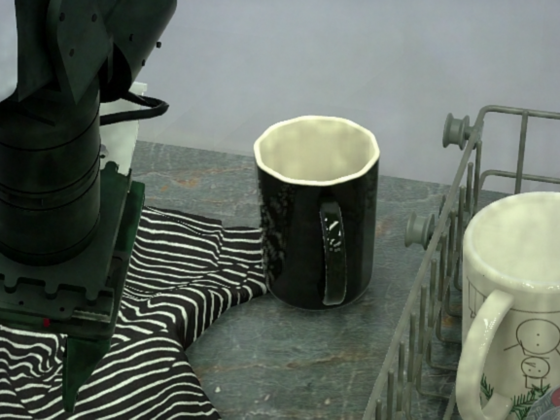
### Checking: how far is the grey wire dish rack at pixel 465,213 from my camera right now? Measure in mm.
1195

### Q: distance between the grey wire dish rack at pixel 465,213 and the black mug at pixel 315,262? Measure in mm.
120

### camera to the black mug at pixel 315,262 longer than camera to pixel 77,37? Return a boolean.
True

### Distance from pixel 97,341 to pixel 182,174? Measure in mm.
515

